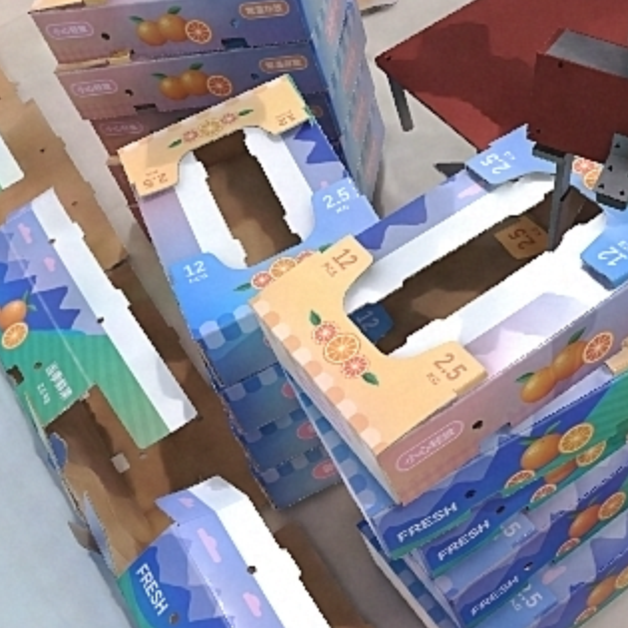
What distance separates the stack box located at <182, 14> from the camera? 155 cm
camera to the spot at pixel <393, 527> distance pls 102 cm
Is the spot at pixel <194, 64> less than 90 cm out from the lens? No
I'd like the distance from the camera to the spot at pixel <373, 300>. 105 cm
Hey, which is nearer the camera, the spot at pixel <339, 304> or the spot at pixel <20, 383>? The spot at pixel <339, 304>
How far into the scene is the spot at pixel <587, 174>, counting from the camera? 107 cm
Give the depth of the spot at pixel <38, 224> relative to the camera. 162 cm
For the log: distance between the stack box located at <182, 14> and the spot at pixel <339, 304>? 68 cm
